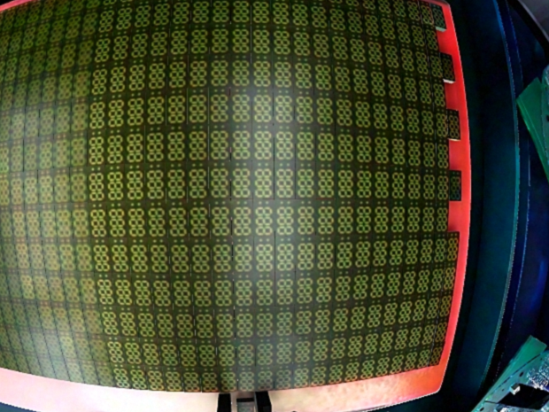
What depth would a depth sensor at the camera report for the green circuit board panel at 530,104? Round it. Roughly 17 centimeters.
The surface at 389,9 nearer to the lens than the surface at 543,190? Yes.
I'm wondering how far the green circuit board panel at 530,104 is from the surface at 529,320. Round it. Roughly 20 centimeters.
Find which of the surface at 428,405 and the surface at 251,272 lies farther from the camera. The surface at 428,405.
Which sits closer to the camera, the surface at 475,151 or the surface at 110,121, in this frame? The surface at 110,121.
Is the separation between the surface at 529,320 and the camera under 38 centimeters? Yes.
